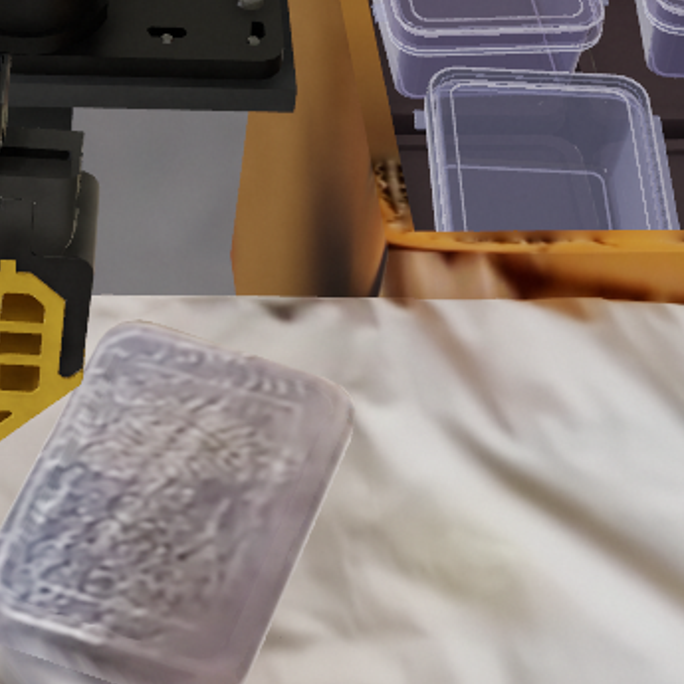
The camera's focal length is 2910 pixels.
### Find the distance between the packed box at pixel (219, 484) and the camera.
940 millimeters

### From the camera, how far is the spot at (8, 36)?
1086 millimeters

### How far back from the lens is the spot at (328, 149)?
1179 millimeters

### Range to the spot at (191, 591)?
910 millimeters

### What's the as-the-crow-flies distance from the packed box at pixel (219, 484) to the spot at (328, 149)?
271 millimeters

